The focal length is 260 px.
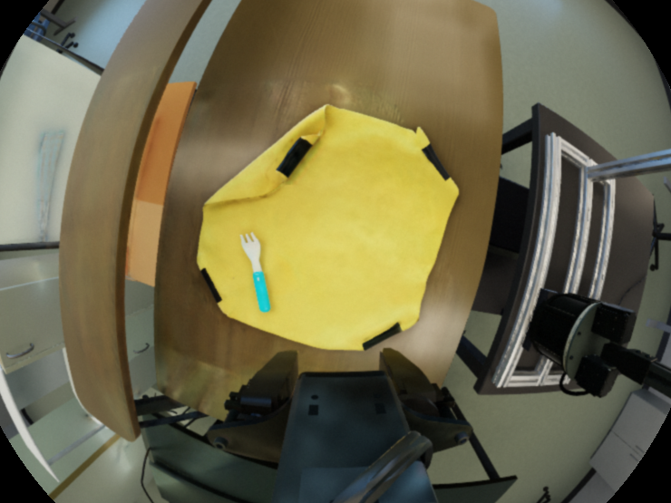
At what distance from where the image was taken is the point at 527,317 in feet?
0.91

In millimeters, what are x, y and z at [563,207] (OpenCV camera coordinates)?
(350, -65, 284)

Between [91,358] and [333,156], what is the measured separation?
1.296ft

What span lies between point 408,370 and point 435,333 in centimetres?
22.9

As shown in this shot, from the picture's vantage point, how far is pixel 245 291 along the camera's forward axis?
0.31m

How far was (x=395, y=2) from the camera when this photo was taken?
265mm

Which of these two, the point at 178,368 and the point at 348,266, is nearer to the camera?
the point at 348,266

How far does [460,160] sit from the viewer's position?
0.29 m

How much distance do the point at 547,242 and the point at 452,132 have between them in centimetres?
19.6

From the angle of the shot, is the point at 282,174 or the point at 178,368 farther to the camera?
the point at 178,368

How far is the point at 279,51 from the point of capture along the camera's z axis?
28.1cm

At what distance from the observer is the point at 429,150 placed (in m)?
0.27

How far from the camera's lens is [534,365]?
307mm

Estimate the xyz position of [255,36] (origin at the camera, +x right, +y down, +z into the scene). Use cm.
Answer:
(-11.8, -32.0, 27.8)

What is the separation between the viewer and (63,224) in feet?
0.60

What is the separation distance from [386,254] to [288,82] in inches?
10.01

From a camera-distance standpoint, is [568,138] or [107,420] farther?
[568,138]
